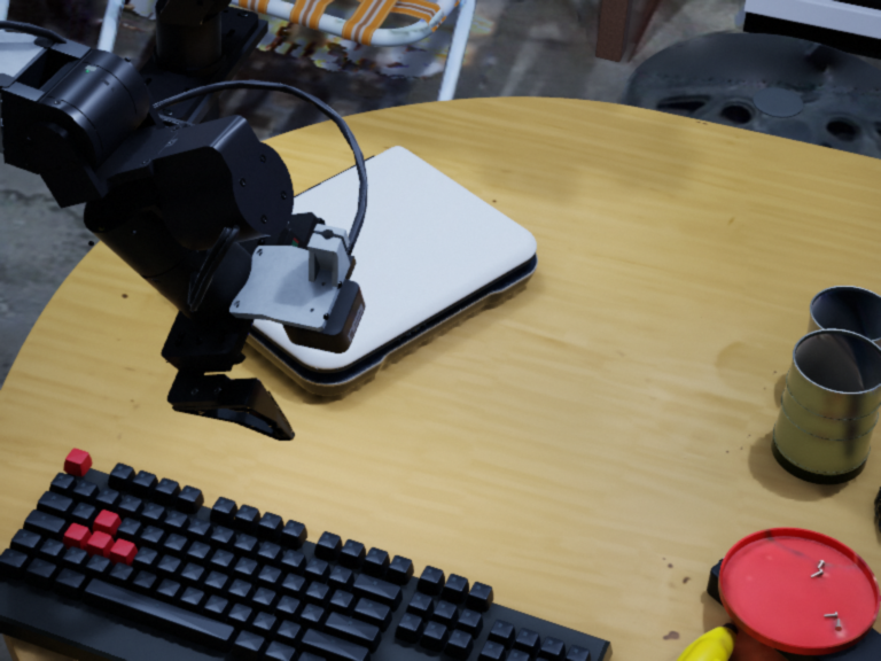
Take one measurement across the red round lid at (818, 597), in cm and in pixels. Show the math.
True size ≈ 12.0 cm
Endpoints: (721, 565), (876, 617)
Apparent size = √((876 - 721)² + (617 - 565)²) = 163 px
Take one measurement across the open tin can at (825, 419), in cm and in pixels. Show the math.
True size ≈ 12.6 cm
Endpoints: (810, 482), (848, 331)
Apparent size = √((848 - 810)² + (482 - 331)²) = 156 px
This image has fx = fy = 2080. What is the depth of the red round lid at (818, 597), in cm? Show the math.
Depth = focal length · true size / apparent size = 2080 · 12.0 / 163 = 153.1 cm
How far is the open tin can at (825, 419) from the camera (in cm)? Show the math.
Depth = focal length · true size / apparent size = 2080 · 12.6 / 156 = 168.0 cm
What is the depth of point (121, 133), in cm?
125.3
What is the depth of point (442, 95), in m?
3.001
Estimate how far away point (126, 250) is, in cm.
127.6
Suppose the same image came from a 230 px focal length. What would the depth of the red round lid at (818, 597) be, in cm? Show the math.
Depth = focal length · true size / apparent size = 230 · 12.0 / 163 = 16.9 cm
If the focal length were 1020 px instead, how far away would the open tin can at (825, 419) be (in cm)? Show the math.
Depth = focal length · true size / apparent size = 1020 · 12.6 / 156 = 82.4 cm
